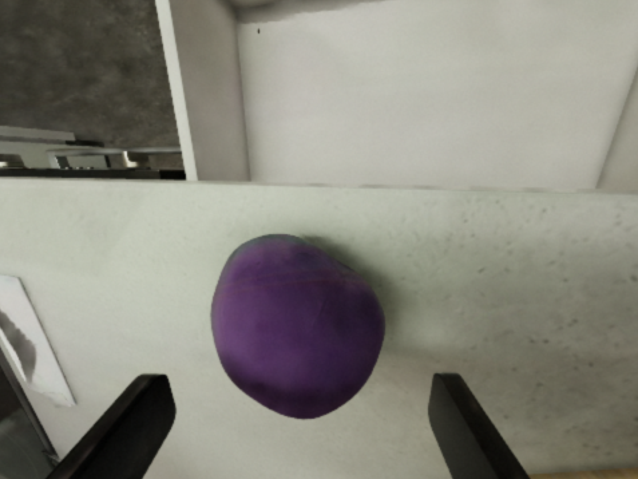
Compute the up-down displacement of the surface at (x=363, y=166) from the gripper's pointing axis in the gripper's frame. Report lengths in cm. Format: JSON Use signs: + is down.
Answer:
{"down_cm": -7.2}
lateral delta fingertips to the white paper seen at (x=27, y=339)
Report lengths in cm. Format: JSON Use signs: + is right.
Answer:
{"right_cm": -31.9}
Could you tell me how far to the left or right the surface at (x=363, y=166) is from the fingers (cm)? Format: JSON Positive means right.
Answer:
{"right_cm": 5.4}
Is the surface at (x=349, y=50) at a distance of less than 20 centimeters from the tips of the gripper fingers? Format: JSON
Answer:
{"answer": false}
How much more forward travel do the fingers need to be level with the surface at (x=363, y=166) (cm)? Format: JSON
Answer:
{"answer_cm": 20.5}
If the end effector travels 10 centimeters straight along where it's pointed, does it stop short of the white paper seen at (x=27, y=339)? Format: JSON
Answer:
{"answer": true}
